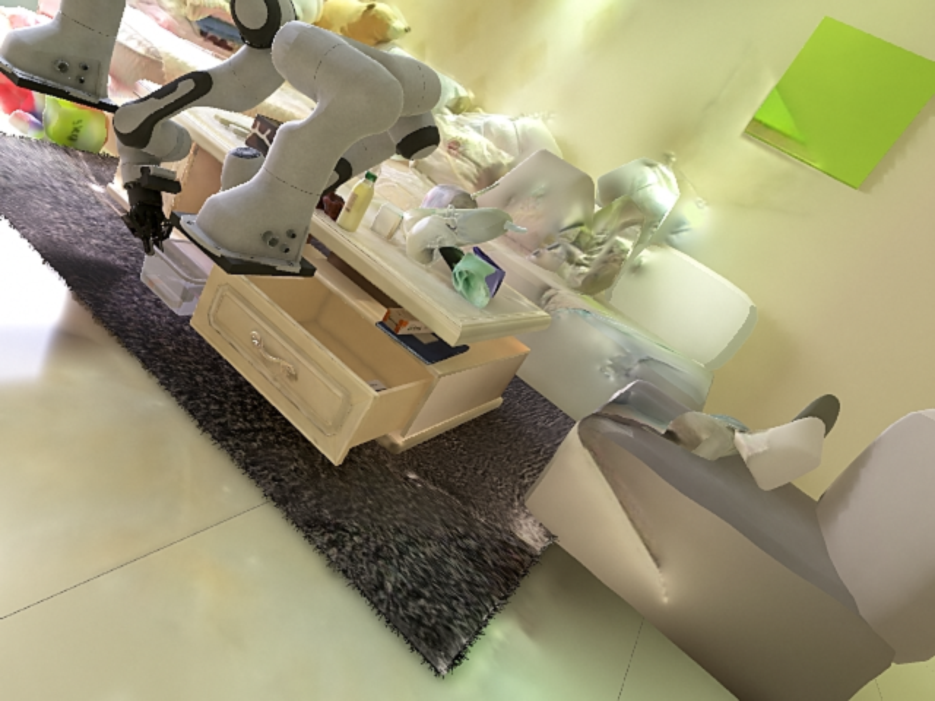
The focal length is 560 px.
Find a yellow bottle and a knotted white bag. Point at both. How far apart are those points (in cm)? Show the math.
Yellow bottle: at (361, 193), depth ≈ 144.1 cm
Knotted white bag: at (430, 240), depth ≈ 155.9 cm
Difference across the image ≈ 19.5 cm
Depth difference = 155.9 - 144.1 = 11.8 cm
Straight-line distance = √(difference across the image² + depth difference²) = √(19.5² + 11.8²) = 22.8 cm
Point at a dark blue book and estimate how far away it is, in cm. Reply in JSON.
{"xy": [430, 346], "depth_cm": 146.3}
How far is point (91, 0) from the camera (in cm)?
117.6
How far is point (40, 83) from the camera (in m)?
1.162
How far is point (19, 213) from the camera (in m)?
1.546
